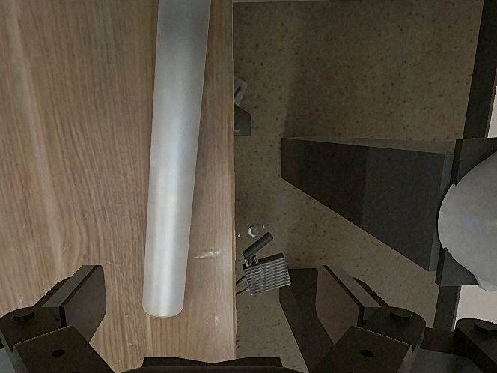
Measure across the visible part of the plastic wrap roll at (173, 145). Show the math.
Physical size ≈ 4.5 cm
Edges: (151, 145), (197, 147)
Apparent size = √((197 − 151)² + (147 − 145)²) = 46 px
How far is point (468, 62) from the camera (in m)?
1.149
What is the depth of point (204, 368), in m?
0.073
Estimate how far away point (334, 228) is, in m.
1.305
